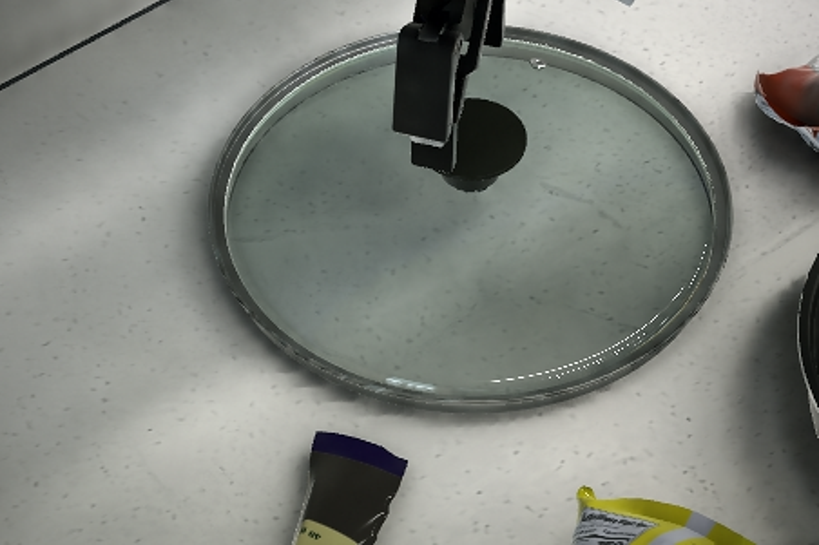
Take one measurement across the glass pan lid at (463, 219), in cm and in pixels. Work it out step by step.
Physical span: about 27.7 cm
Edge pixels: (208, 219), (733, 219)
Span in the image = 733 - 208 = 525 px
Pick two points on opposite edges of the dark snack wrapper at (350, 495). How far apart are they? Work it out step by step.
Physical span: about 4.1 cm
Edge pixels: (308, 487), (389, 503)
Span in the image = sqrt((389 - 308)^2 + (503 - 487)^2) = 83 px
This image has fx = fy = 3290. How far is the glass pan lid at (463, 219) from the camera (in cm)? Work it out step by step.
Depth = focal length * physical span / span in the image = 3290 * 27.7 / 525 = 173.6 cm
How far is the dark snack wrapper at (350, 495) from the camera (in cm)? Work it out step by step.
Depth = focal length * physical span / span in the image = 3290 * 4.1 / 83 = 162.5 cm
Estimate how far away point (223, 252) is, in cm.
172.0
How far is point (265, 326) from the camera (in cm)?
167.8
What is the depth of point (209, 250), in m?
1.74
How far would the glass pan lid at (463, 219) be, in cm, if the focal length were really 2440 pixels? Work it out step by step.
Depth = focal length * physical span / span in the image = 2440 * 27.7 / 525 = 128.7 cm
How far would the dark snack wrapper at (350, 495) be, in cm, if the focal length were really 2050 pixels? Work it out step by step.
Depth = focal length * physical span / span in the image = 2050 * 4.1 / 83 = 101.3 cm
